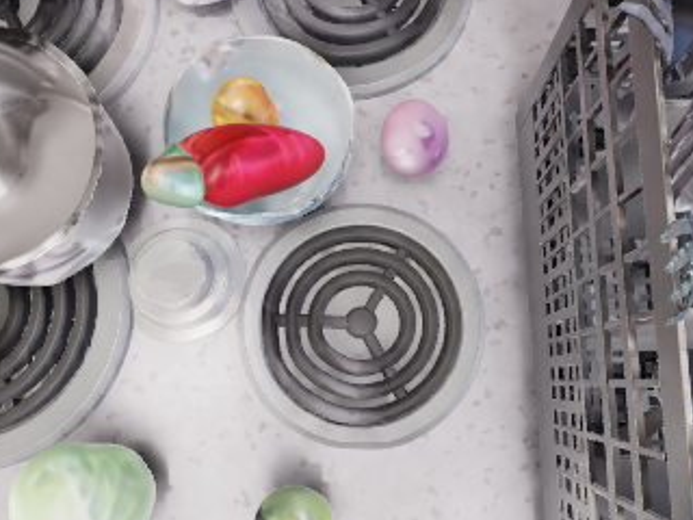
Prompt: Give the 3D distance separating the red toy pepper @ (187, 167) and the green toy cabbage @ (72, 497). (Unit: m)
Response: 0.135

Prompt: Which of these two is further from the camera: the red toy pepper @ (187, 167), the silver saucepan @ (31, 206)?
Response: silver saucepan

Prompt: The spot at pixel (191, 105) vs the green toy cabbage @ (72, 497): how much deeper into the scene is the first, in m?
Response: 0.073

Prompt: What is the distance between the camera and the spot at pixel (74, 328), in m?
Response: 0.225

